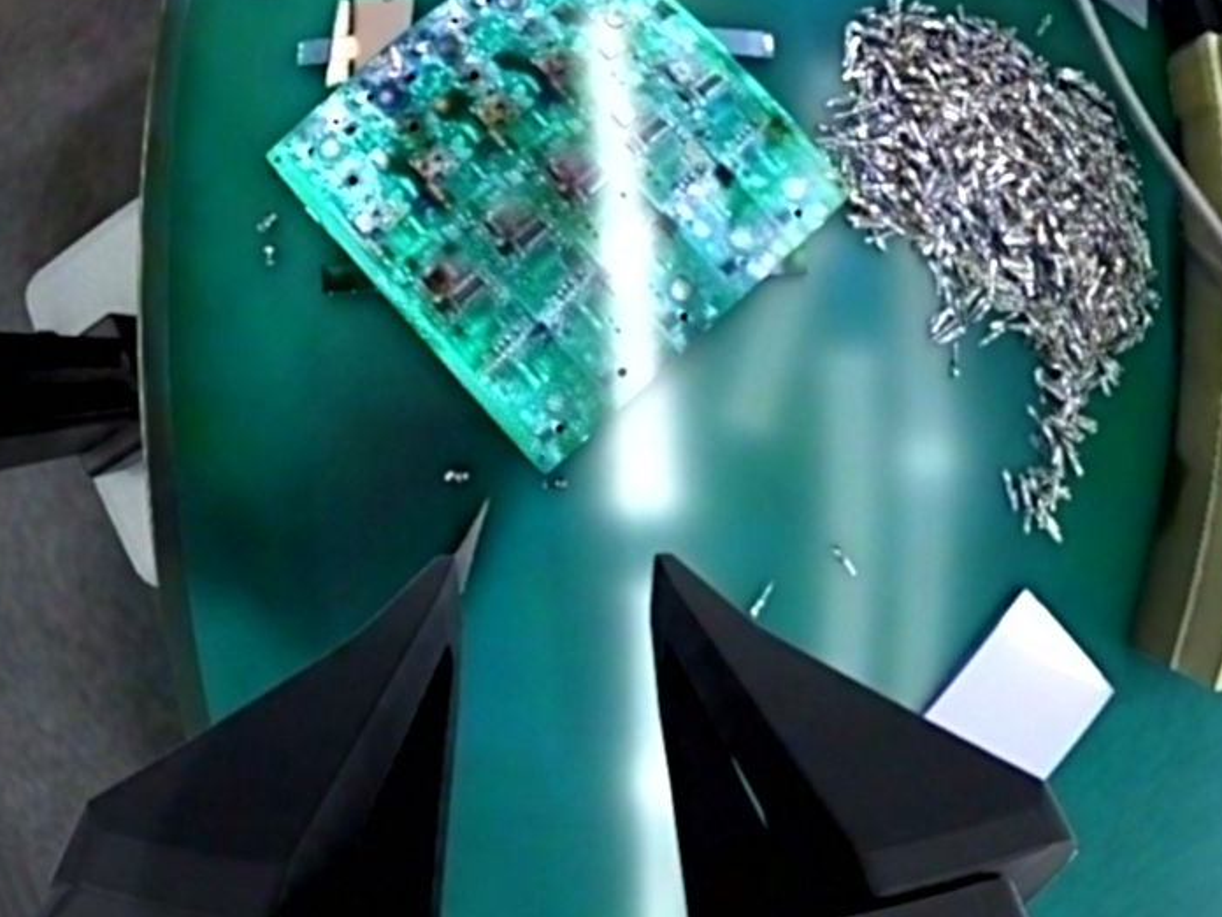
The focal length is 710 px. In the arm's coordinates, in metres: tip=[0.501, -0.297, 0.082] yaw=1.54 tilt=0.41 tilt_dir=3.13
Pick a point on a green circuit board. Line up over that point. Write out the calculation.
Green circuit board: pixel (522, 273)
Going straight down, the gripper lands at: (552, 472)
Offset right in the picture ≈ -0.008 m
Offset up in the picture ≈ 0.067 m
Picture right, in the arm's axes = (cos(yaw), sin(yaw)) = (cos(1.54), sin(1.54)) = (0.031, 1.000)
Picture up, in the arm's axes = (-sin(yaw), cos(yaw)) = (-1.000, 0.031)
Move = offset right * picture right + offset up * picture up = -0.008 * (0.031, 1.000) + 0.067 * (-1.000, 0.031) = (-0.067, -0.006) m
New position = tip + move = (0.501, -0.297) + (-0.067, -0.006) = (0.434, -0.303) m
Length of the move = sqrt((-0.067)^2 + (-0.006)^2) = 0.067 m
Lined up to begin with (within 0.02 m)? 0.067 >= 0.02, so no
